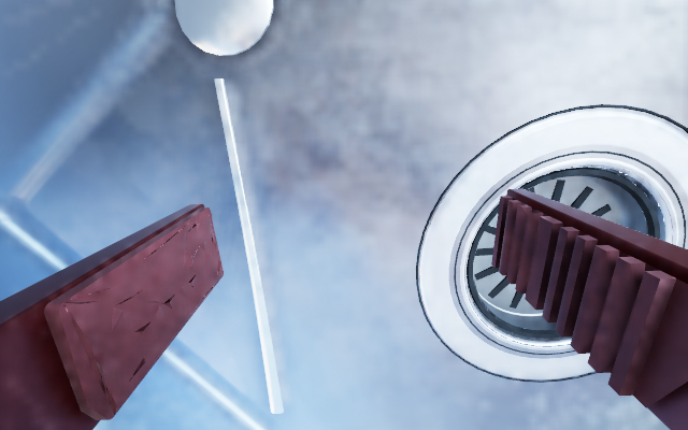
- Give the depth of pixel (30, 229) relative to the camera. No need to be exact. Spell it out.
- eleven centimetres
- What's the camera's distance to pixel (427, 425)? No need to be exact. Spell it out.
- thirteen centimetres
- Is pixel (469, 62) or is pixel (285, 321) the farther one from the camera?
- pixel (285, 321)
- Identify the one closer to the camera: pixel (130, 177) or pixel (458, 388).
- pixel (130, 177)
